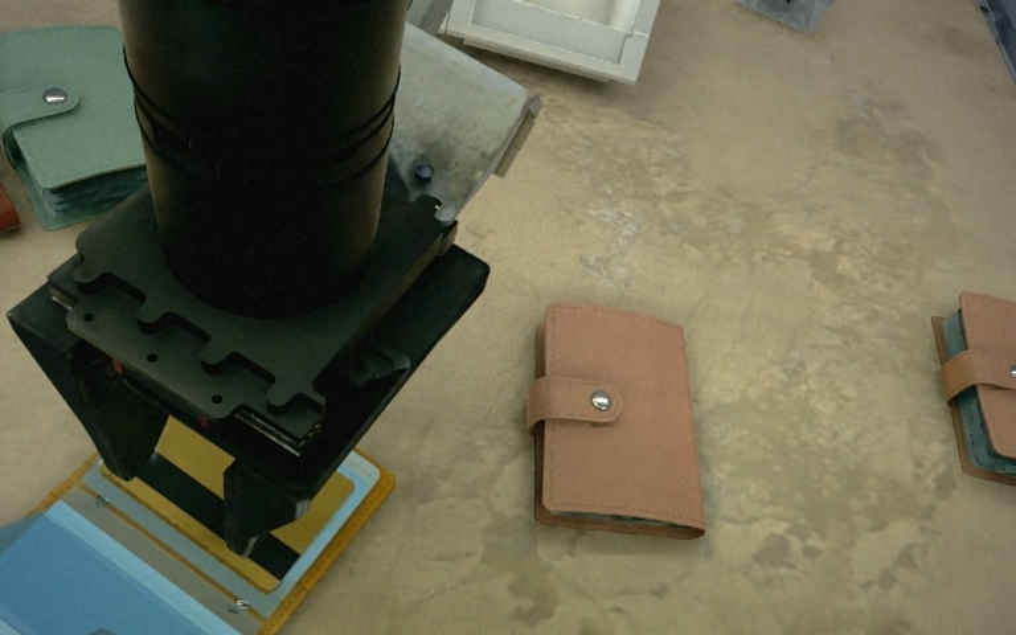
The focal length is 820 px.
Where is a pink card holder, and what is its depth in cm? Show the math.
Position in the image: (634, 429)
Edge pixels: (617, 308), (617, 533)
Size in the image = 533 - 308 = 225 px
Actual size ≈ 10.9 cm
Distance = focal length × actual size / size in the image = 820 × 10.9 / 225 = 39.7 cm
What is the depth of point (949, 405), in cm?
45.9
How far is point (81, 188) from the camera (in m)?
0.386
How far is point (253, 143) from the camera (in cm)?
16.3
